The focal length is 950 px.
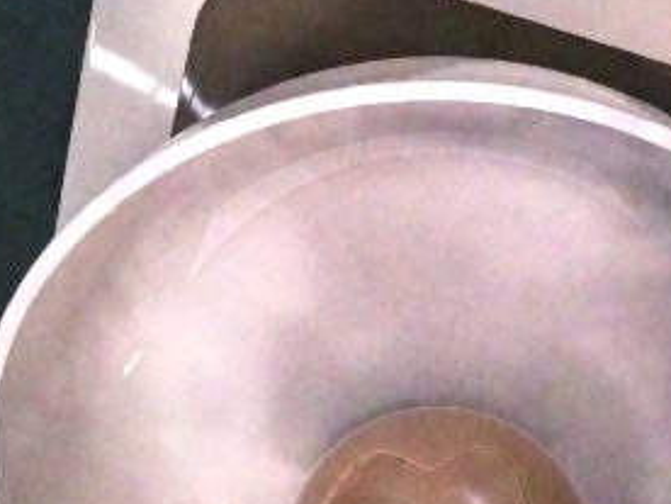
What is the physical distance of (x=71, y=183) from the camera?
0.468 ft

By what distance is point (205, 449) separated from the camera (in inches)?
6.14

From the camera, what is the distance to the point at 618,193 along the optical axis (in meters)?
0.13

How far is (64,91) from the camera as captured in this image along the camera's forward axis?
17.2cm

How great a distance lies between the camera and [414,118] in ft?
0.41

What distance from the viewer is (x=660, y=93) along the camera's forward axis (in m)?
0.13

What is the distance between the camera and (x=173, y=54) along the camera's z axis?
132 mm

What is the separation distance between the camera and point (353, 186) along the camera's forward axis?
13.3 cm

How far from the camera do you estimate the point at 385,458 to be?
0.15 meters
